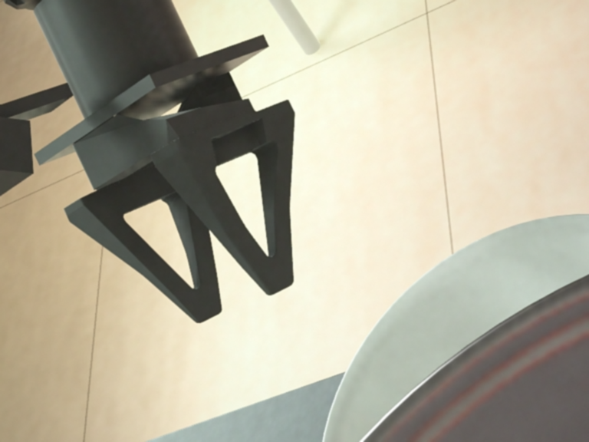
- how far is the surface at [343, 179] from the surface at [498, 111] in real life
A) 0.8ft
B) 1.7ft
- A
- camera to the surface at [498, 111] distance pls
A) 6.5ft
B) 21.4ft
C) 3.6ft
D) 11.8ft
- A
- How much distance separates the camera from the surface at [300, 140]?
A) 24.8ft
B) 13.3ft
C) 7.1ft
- C
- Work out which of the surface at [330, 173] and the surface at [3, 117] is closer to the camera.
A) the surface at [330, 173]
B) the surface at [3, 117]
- B
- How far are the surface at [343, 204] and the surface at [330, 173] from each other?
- 0.2ft
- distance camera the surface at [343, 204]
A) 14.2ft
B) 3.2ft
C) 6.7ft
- C
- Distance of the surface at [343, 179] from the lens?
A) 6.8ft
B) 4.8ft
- A
